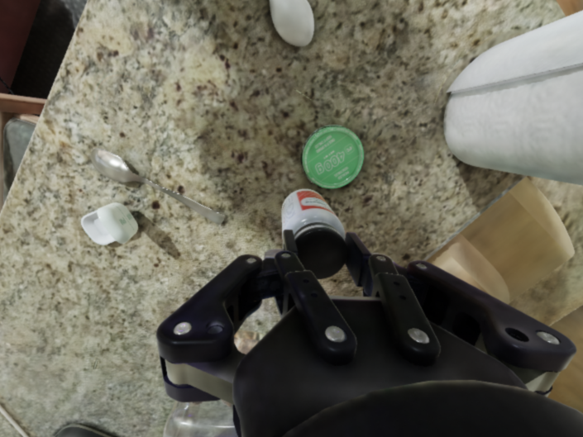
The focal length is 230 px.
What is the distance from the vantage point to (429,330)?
73mm

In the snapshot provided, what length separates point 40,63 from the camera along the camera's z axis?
39.96 inches

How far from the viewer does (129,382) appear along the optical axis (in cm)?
40.5

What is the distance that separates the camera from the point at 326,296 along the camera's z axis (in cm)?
8.4

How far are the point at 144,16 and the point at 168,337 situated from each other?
30.6 cm

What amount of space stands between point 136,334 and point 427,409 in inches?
18.27

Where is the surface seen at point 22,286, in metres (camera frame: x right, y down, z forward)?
(-0.402, 0.101, 0.325)

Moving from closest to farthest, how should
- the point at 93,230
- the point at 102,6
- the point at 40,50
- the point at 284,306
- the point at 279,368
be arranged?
the point at 279,368
the point at 284,306
the point at 102,6
the point at 93,230
the point at 40,50

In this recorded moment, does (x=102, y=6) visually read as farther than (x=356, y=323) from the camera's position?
Yes

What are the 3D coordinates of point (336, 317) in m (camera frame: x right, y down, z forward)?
(0.014, 0.032, 0.075)

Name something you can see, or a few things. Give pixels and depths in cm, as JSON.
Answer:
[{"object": "metal spoon", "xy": [105, 166], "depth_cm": 25.8}, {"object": "white spoon", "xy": [293, 15], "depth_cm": 22.1}, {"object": "small white plastic pill box", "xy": [118, 229], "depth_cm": 23.6}]

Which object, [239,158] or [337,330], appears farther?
[239,158]

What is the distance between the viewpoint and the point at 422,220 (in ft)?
1.047

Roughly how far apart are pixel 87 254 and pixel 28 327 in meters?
0.189

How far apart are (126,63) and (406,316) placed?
332mm

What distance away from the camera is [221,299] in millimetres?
86

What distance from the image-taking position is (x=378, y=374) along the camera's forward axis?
0.065 meters

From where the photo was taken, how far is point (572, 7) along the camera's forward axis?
106.5 cm
